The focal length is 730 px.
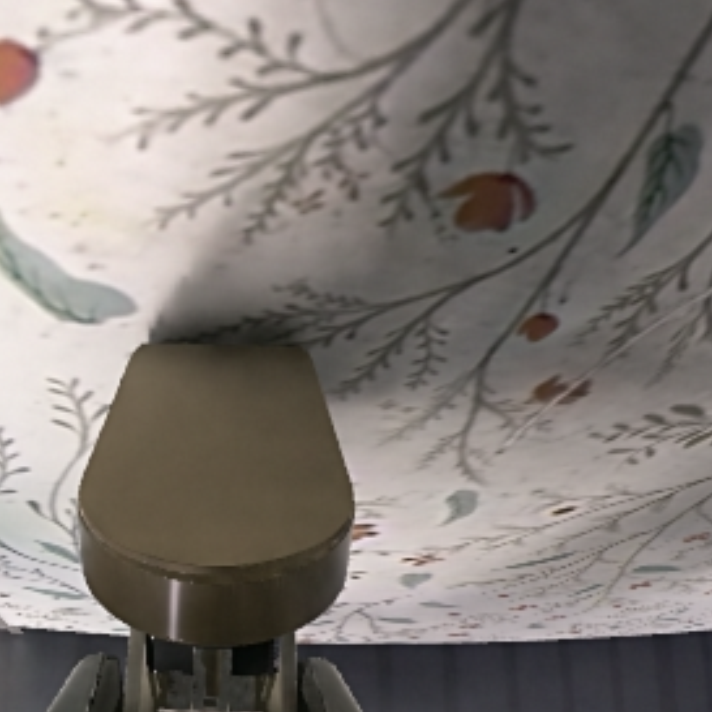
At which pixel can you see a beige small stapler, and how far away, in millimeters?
[241, 478], 69 millimeters

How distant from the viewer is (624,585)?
0.32 metres

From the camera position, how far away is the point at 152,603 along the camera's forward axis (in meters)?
0.06

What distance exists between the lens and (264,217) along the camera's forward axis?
0.291ft

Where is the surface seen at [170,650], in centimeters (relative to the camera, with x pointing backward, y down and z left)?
(-6.9, 3.1, 1.9)

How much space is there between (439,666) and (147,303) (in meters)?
0.51

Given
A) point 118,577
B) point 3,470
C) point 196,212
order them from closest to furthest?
point 118,577
point 196,212
point 3,470

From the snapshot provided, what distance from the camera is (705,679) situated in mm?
614

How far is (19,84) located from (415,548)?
198 millimetres

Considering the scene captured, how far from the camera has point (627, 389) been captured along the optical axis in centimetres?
13.6

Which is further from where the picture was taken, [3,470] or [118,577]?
[3,470]

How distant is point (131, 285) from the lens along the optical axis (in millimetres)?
99

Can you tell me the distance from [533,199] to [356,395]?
57 millimetres

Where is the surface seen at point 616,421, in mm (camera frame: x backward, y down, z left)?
(-148, 13, -56)

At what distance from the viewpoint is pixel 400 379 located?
12.8cm

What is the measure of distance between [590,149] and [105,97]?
0.05m

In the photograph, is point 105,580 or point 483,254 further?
point 483,254

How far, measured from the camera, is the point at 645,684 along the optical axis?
58.7cm
